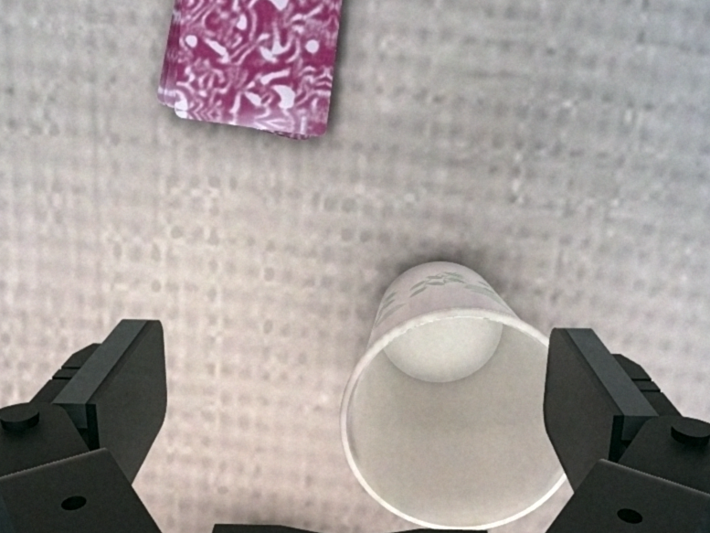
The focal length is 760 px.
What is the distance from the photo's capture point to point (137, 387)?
5.18 inches

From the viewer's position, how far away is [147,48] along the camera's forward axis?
0.926 ft

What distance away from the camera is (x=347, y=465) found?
0.329 m

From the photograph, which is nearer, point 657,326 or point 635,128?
point 635,128

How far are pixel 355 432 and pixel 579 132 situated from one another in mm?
143

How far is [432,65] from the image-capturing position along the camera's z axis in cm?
28.1

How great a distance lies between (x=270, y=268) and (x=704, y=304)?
17.5 cm

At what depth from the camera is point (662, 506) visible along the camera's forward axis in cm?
8.0

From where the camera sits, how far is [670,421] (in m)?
0.107

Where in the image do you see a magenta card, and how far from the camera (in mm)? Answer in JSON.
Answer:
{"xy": [172, 76], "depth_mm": 279}

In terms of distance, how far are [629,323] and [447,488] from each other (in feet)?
0.366

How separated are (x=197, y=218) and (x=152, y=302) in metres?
0.041

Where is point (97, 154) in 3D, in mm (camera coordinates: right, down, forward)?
(-101, -44, 294)

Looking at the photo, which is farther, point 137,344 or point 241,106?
point 241,106

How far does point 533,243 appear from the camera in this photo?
0.982 feet

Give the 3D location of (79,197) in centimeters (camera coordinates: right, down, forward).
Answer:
(-11.0, -2.8, 29.9)

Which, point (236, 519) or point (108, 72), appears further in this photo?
point (236, 519)

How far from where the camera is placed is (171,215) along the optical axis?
0.300 m
